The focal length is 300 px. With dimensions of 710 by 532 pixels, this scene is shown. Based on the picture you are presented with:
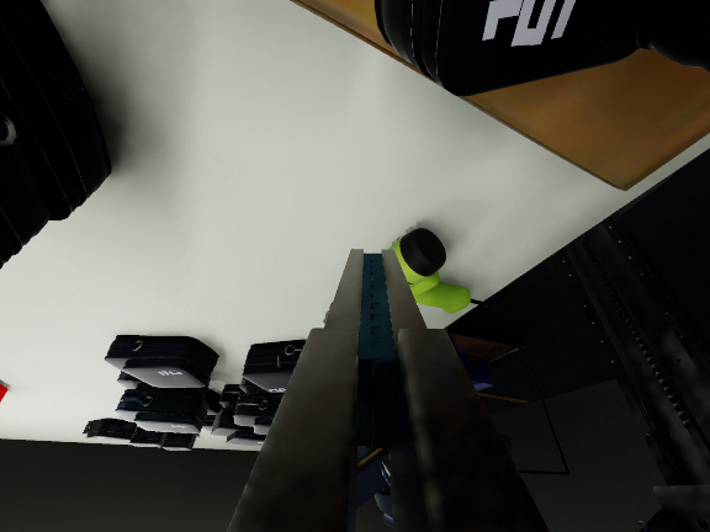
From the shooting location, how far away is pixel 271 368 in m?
0.628

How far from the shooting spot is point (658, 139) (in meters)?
0.258

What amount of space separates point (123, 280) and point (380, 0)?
52.6 centimetres

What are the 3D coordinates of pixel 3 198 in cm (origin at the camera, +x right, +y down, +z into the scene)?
(-24.5, -4.7, 23.1)

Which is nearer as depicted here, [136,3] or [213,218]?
[136,3]

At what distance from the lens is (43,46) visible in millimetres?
224

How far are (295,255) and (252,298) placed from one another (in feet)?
0.491

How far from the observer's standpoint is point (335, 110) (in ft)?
0.862

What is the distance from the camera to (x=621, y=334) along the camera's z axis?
0.553m

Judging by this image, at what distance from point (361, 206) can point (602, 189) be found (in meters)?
0.264

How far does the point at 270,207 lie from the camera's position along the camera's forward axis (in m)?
0.357

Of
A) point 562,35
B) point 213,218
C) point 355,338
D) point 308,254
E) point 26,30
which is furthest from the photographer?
point 308,254

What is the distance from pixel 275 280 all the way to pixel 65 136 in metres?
0.274

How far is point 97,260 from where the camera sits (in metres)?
0.454

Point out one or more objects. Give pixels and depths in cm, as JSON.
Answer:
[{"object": "black case", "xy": [147, 352], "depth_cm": 62.8}]

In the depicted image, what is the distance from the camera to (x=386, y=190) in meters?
0.327

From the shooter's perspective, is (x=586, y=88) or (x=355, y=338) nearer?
(x=355, y=338)

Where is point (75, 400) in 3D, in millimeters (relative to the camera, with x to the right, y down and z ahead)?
(-954, 466, 1116)
